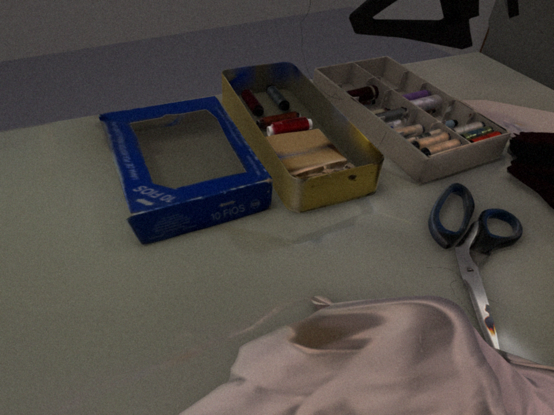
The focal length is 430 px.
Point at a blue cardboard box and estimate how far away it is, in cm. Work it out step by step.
Location: (186, 161)
Endpoints: (119, 180), (250, 146)
Apparent size = sqrt((250 - 119)**2 + (180 - 146)**2) = 135 px
Real size ~ 13.9 cm
Distance from the camera = focal length * real size / apparent size = 430 * 13.9 / 135 = 44.3 cm
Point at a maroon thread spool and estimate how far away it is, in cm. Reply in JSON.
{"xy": [256, 106], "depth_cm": 57.9}
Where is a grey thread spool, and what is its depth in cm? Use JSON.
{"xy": [284, 107], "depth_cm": 60.3}
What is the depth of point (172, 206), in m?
0.396
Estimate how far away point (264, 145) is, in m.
0.476
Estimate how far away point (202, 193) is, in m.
0.409
